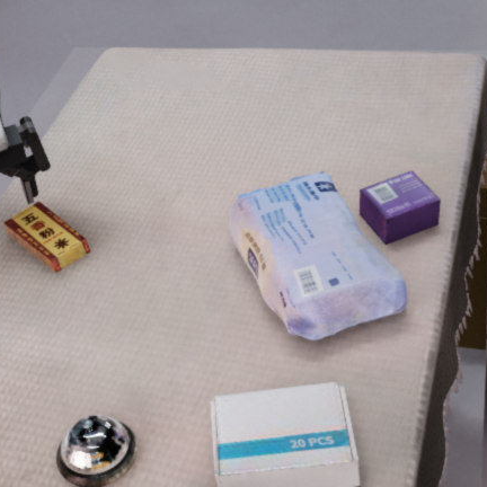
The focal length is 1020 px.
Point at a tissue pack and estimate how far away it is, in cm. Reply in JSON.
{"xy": [299, 219], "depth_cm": 114.0}
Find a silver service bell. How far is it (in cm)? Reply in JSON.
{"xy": [98, 457], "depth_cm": 98.7}
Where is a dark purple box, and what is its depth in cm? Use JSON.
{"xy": [388, 200], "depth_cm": 117.0}
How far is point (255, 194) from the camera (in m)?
1.191
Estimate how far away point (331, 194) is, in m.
1.164
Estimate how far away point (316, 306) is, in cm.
105.1
